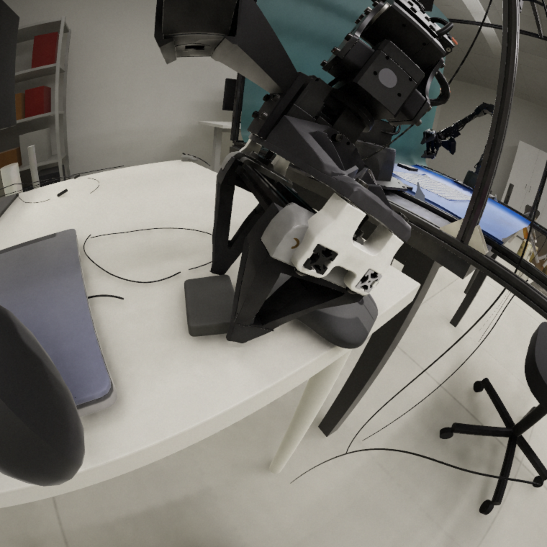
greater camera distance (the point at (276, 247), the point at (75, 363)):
the point at (75, 363)
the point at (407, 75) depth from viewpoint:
3.7 inches
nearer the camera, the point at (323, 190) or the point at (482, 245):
the point at (482, 245)
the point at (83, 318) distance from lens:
5.7 inches
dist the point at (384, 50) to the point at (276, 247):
4.3 inches
